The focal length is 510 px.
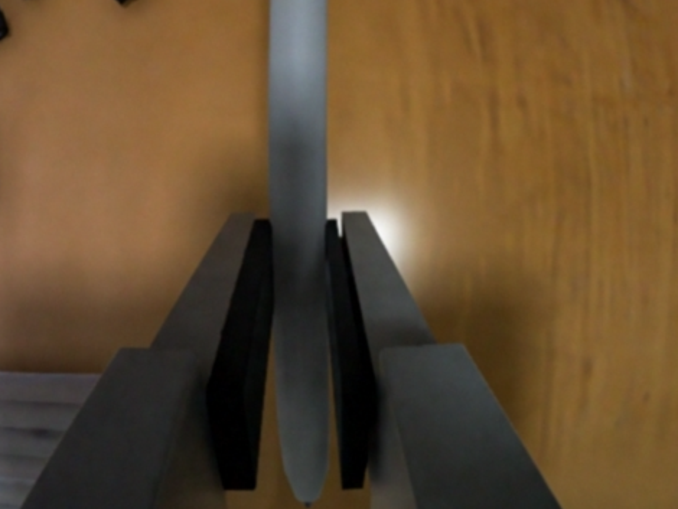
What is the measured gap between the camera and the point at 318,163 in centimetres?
7.5

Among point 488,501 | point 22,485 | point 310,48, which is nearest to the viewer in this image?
point 488,501

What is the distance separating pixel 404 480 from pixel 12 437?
15.6cm

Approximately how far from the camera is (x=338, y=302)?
0.180ft

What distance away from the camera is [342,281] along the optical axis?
0.195ft

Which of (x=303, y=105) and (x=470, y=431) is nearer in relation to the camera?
(x=470, y=431)

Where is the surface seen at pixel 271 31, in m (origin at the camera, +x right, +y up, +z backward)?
(-0.010, 0.034, -0.071)

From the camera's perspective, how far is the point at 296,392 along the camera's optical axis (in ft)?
0.26

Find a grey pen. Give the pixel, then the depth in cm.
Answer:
[309, 430], 8.1 cm

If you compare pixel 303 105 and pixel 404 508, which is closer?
pixel 404 508

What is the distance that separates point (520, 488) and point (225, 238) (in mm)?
54

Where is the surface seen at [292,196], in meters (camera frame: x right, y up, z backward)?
(-0.007, 0.008, -0.074)

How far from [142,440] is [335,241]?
4.7cm

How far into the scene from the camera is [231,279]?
58mm

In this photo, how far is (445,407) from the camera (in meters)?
0.03

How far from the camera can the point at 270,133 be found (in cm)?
7.5

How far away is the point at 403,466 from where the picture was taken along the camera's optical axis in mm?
28
